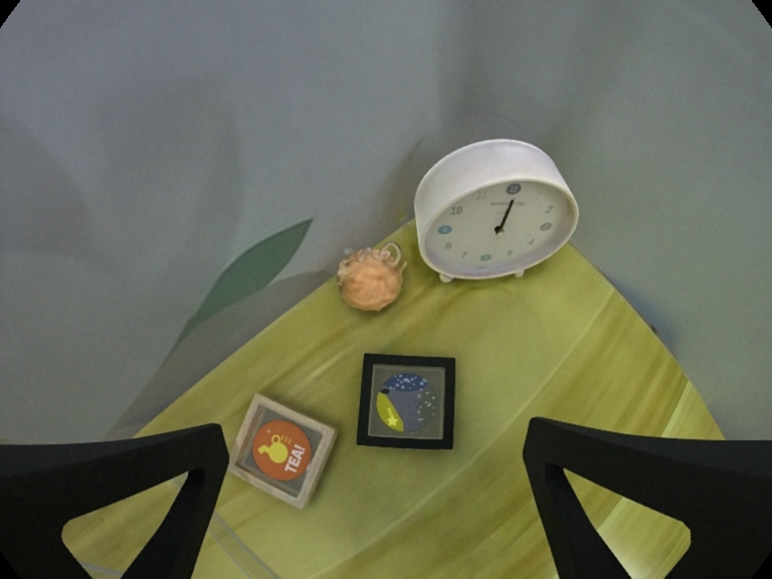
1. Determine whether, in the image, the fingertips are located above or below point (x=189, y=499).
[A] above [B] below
A
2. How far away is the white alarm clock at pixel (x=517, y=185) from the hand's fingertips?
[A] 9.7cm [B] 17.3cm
B
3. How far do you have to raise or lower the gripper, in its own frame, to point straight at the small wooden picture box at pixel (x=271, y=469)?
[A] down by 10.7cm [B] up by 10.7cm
A
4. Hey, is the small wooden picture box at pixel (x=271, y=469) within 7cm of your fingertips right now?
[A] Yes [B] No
B
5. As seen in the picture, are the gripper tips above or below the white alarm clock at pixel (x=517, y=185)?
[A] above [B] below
B
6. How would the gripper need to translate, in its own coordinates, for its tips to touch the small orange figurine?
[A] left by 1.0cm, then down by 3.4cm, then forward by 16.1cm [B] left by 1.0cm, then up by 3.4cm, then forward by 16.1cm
B
